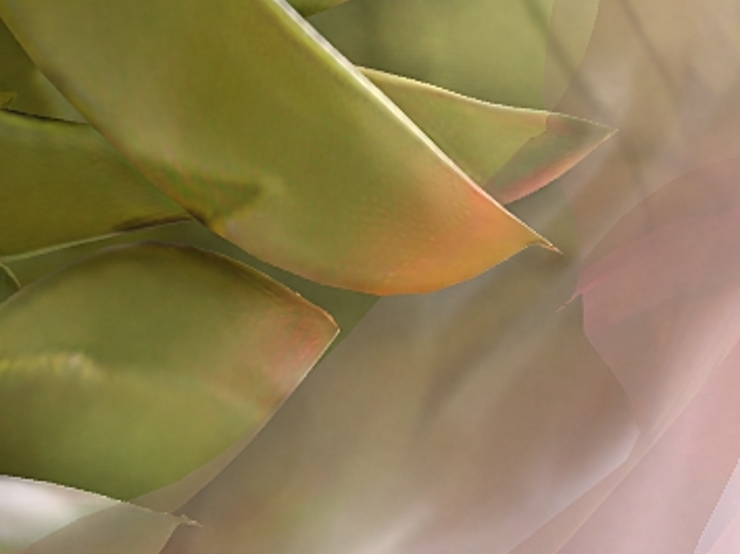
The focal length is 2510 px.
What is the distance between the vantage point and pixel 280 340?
274 millimetres

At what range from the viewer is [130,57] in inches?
10.63

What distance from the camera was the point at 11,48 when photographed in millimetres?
288

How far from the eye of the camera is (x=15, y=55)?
0.945ft

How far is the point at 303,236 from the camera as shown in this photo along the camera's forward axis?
0.888ft

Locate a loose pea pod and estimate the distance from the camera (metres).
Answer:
[324,194], 0.273 metres

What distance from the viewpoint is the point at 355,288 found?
0.272m

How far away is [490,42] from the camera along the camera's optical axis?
305 millimetres

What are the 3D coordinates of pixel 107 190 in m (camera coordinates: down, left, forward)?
(-0.009, 0.028, 0.270)

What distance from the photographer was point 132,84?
26.9 centimetres
